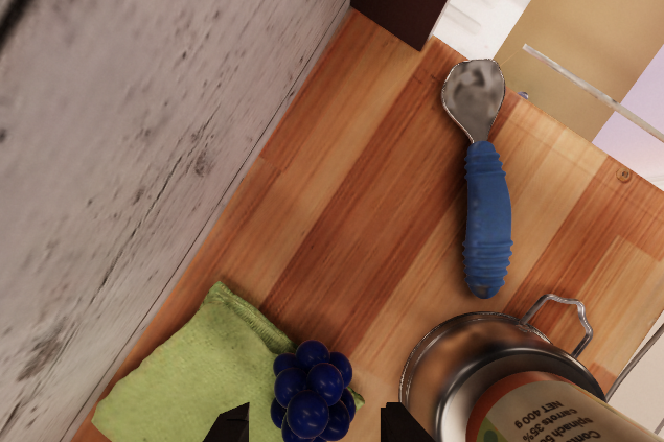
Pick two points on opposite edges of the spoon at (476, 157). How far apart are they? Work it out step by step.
Physical size ~ 13.0 cm
Edge pixels: (472, 59), (483, 298)
Size in pixels = sqrt((483 - 472)**2 + (298 - 59)**2) = 239 px
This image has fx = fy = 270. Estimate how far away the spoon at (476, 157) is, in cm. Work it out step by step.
Distance from the camera = focal length * physical size / size in pixels = 270 * 13.0 / 239 = 14.7 cm
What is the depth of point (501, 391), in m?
0.119
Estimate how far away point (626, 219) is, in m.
0.155
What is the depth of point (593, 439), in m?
0.088
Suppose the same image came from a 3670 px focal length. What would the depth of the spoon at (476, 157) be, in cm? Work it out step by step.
Distance from the camera = focal length * physical size / size in pixels = 3670 * 13.0 / 239 = 199.6 cm
